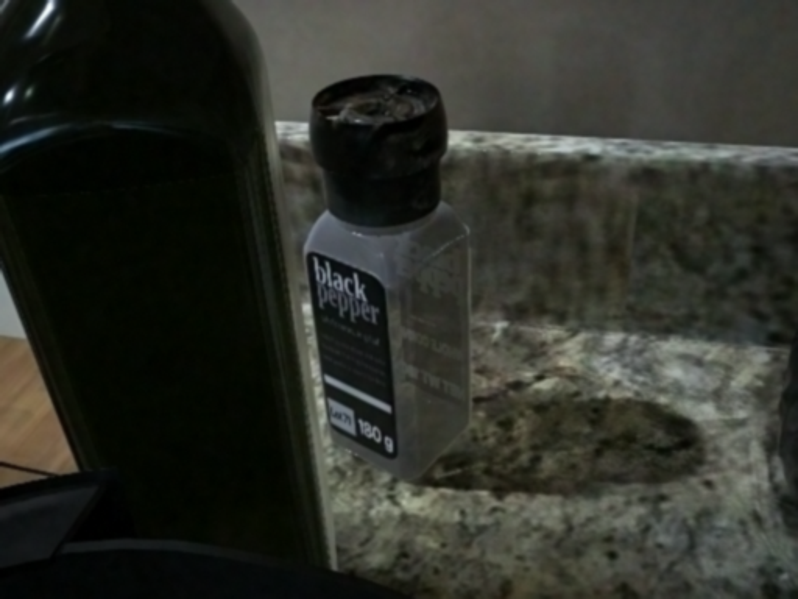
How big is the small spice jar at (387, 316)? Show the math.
Actual span: about 17.3 cm
Endpoints: (384, 75), (390, 473)
Span in the image = sqrt((390 - 384)^2 + (473 - 75)^2) = 398 px
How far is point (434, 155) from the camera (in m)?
0.314
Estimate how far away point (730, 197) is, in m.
0.409
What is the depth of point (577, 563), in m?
0.349
